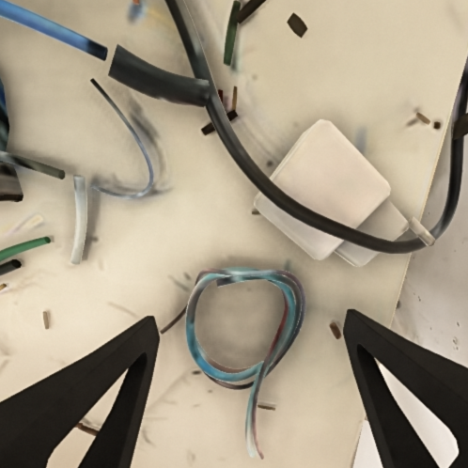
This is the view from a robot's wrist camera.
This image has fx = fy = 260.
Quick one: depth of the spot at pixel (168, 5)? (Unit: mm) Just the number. 82
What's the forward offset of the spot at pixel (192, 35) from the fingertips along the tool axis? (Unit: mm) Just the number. 22
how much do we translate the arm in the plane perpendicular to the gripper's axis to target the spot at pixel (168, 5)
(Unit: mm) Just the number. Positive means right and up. -24, 109
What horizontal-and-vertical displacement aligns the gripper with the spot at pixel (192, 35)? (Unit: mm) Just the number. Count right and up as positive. -17, 102
